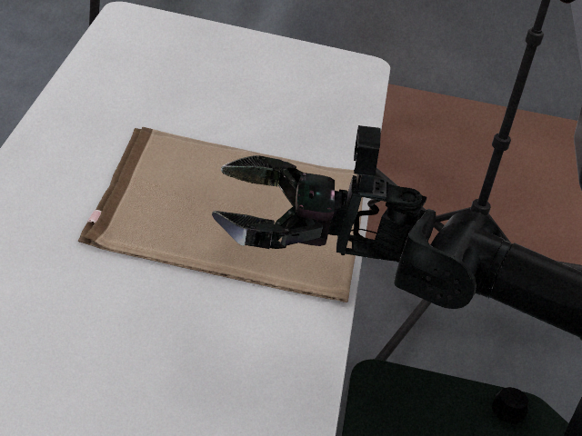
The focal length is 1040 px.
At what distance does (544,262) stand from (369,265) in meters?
1.599

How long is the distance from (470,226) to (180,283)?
1.379 ft

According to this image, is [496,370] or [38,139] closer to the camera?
[38,139]

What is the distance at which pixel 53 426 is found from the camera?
1216 millimetres

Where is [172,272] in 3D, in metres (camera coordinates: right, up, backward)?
(-0.168, -0.078, -1.474)

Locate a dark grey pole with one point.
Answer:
(499,142)

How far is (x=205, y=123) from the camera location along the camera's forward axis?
1.814 metres

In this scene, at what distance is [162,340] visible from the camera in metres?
1.362

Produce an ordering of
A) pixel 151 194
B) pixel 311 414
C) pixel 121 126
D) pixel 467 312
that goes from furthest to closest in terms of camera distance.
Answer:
pixel 467 312 > pixel 121 126 > pixel 151 194 > pixel 311 414

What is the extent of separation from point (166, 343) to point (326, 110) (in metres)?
0.707

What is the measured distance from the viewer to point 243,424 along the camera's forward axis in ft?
4.156

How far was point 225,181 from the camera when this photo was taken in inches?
65.52

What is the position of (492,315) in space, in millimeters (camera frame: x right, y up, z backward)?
(534, -259, -2763)

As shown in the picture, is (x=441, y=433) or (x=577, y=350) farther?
(x=577, y=350)

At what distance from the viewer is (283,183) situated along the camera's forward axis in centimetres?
136.1

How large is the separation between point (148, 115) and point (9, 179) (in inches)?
12.02

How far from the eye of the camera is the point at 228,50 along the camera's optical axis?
6.716 ft

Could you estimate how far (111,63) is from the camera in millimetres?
1929
